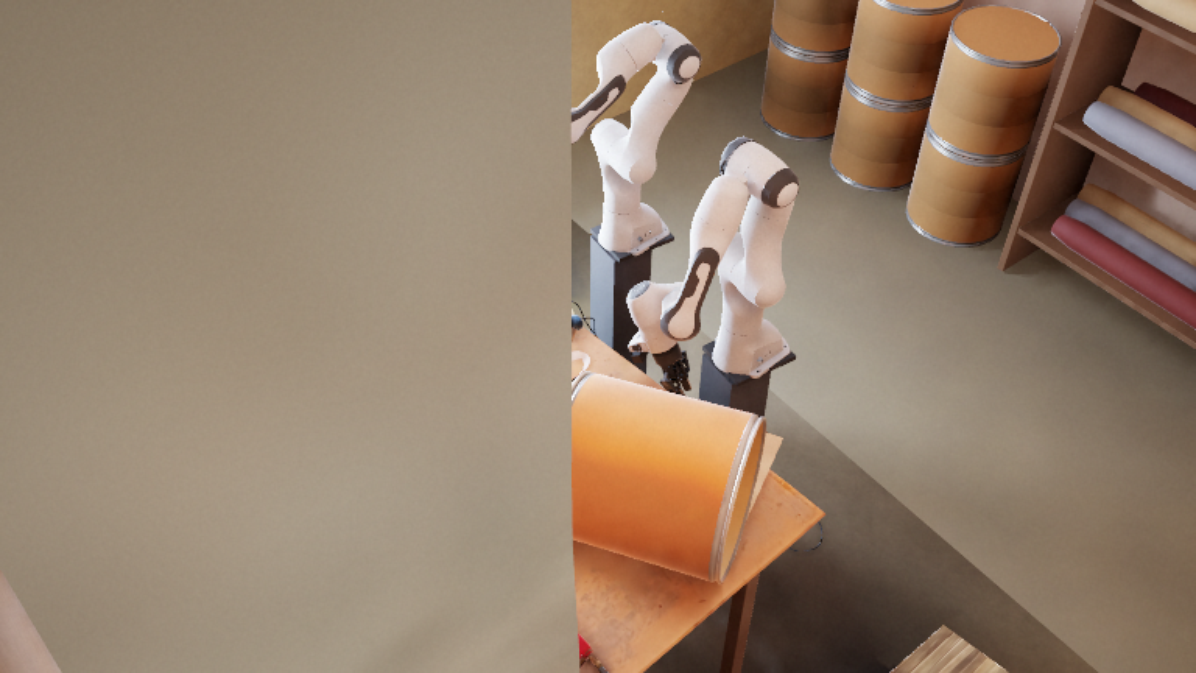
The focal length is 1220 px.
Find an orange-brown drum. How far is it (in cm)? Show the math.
Pixel: (642, 438)
Edge pixels: (632, 557), (674, 394)
Span in the image = sqrt((674 - 632)^2 + (557 - 394)^2) = 168 px
Real span ≈ 38.6 cm
Depth = focal length * real span / span in the image = 1220 * 38.6 / 168 = 280.3 cm
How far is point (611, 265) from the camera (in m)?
3.780
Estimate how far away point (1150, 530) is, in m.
4.026
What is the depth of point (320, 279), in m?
1.450
